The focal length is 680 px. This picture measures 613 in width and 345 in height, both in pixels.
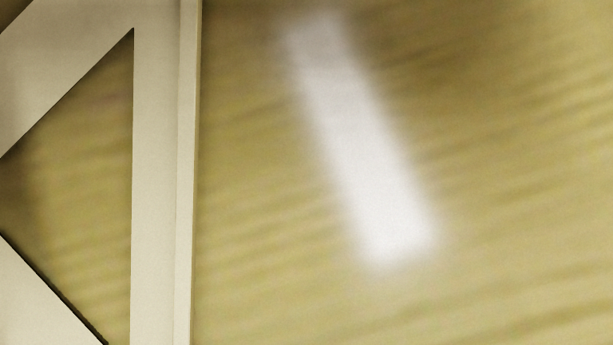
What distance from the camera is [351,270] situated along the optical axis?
148 mm

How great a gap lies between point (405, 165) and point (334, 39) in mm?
31

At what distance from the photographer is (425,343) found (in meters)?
0.149

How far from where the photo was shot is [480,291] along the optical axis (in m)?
0.147

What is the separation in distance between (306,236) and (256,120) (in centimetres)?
2.7

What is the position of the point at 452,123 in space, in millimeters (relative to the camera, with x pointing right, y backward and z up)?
(31, -143, 10)

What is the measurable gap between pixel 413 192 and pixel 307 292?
32mm

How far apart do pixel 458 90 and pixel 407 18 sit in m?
0.018

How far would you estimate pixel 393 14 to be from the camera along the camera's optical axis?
5.58 inches

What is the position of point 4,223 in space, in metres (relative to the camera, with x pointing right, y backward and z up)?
(-0.068, -0.153, -0.011)

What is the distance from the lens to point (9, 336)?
15.3 cm

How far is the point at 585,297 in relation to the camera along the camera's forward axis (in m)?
0.146

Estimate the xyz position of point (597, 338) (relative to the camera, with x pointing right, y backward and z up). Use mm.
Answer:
(63, -146, -36)

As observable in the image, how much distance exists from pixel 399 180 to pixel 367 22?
0.034 m

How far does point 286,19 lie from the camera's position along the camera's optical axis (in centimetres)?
14.3

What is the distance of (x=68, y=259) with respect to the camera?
15.3cm

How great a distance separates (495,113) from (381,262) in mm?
40

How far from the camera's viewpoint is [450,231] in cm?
14.6
